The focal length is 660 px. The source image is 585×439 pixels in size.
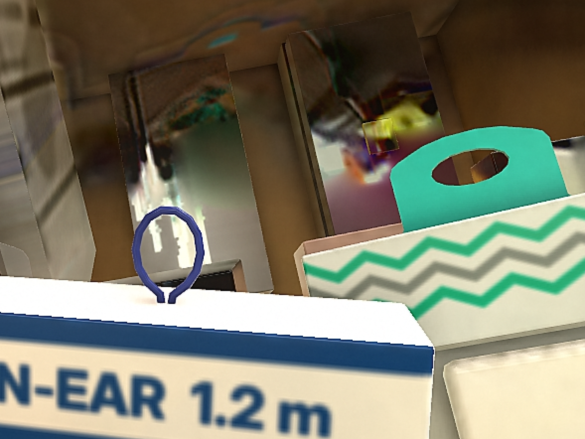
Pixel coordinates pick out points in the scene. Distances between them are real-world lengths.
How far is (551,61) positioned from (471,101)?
10.0 cm

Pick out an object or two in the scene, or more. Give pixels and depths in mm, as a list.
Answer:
- long grey white slab (4, 98): 198 mm

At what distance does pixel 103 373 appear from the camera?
0.105m

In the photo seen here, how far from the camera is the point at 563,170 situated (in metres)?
0.326

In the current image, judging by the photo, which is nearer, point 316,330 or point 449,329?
point 316,330

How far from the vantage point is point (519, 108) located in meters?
0.450

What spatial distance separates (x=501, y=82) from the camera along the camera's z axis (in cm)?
46.4

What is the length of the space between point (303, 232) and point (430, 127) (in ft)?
0.371

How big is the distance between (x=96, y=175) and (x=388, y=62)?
0.226m

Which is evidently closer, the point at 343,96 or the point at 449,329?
the point at 449,329

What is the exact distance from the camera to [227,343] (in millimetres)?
104

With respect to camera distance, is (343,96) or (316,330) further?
(343,96)

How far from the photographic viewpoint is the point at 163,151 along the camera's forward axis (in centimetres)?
46.1

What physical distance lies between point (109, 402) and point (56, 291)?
1.08 inches

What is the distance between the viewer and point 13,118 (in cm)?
20.4

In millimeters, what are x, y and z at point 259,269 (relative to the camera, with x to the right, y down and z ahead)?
(-25, 34, 452)

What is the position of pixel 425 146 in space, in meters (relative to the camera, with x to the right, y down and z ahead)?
(0.034, -0.019, 0.185)

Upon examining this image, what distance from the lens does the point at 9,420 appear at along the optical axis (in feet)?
0.347
